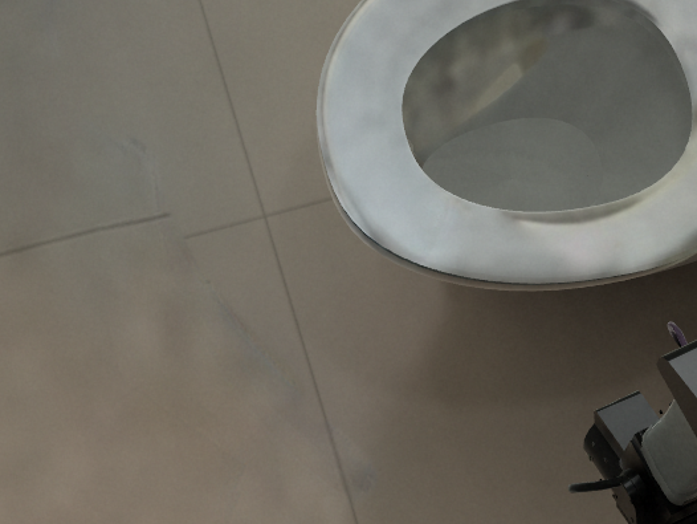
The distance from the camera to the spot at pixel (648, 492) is 1.53 m.
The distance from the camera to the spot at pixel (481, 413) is 2.51 m.
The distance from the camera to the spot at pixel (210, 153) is 2.57 m.
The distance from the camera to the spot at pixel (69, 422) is 2.47 m.
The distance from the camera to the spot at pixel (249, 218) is 2.55 m.
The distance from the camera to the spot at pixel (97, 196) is 2.54 m.
